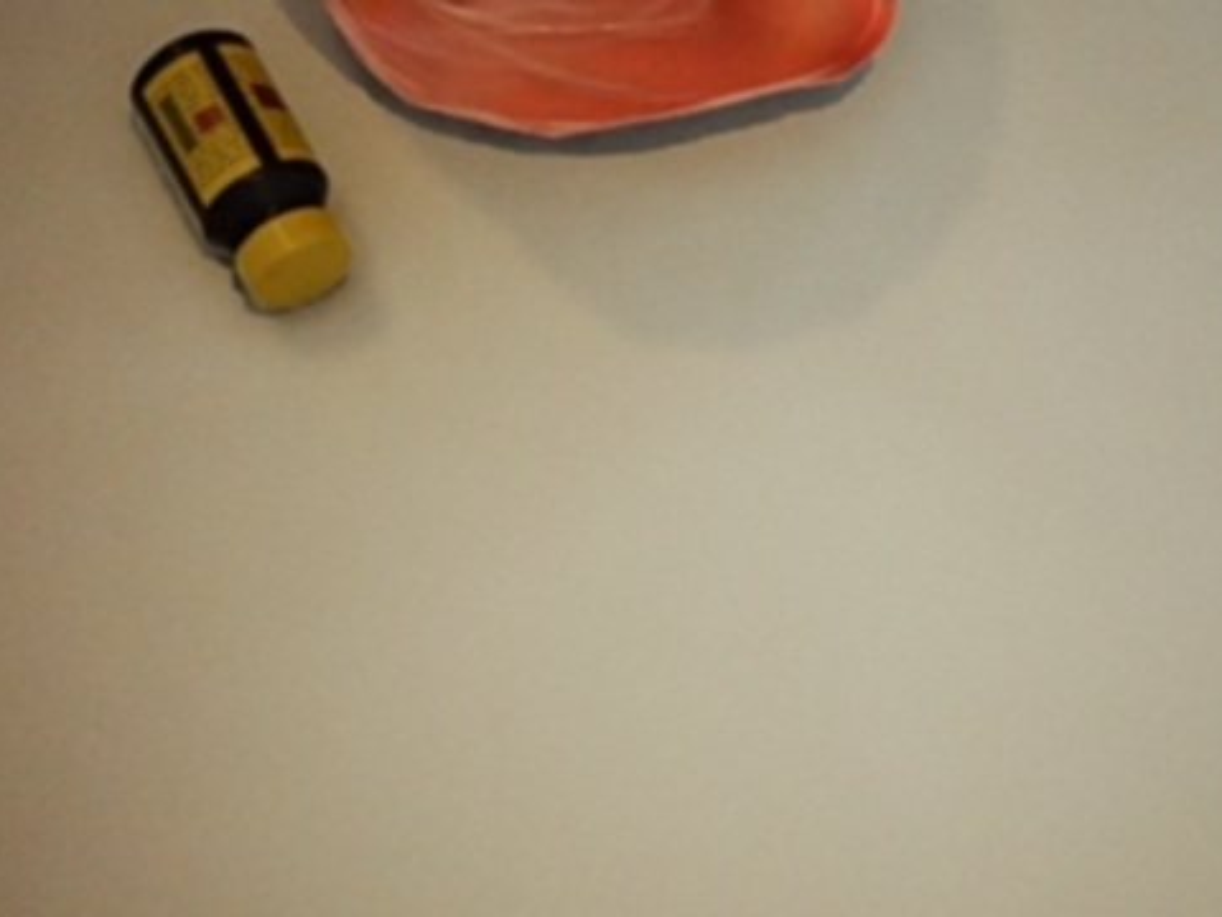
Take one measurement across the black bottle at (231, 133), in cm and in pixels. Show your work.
True size ≈ 5.1 cm
Opposite edges: (165, 170), (285, 104)
Apparent size = √((285 - 165)² + (170 - 104)²) = 137 px
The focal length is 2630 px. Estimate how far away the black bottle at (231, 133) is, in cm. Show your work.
Distance from the camera = focal length × true size / apparent size = 2630 × 5.1 / 137 = 97.9 cm
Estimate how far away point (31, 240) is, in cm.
101.0
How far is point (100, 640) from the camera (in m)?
0.943
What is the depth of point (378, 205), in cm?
103.4
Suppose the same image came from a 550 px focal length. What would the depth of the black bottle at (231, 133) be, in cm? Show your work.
Distance from the camera = focal length × true size / apparent size = 550 × 5.1 / 137 = 20.5 cm
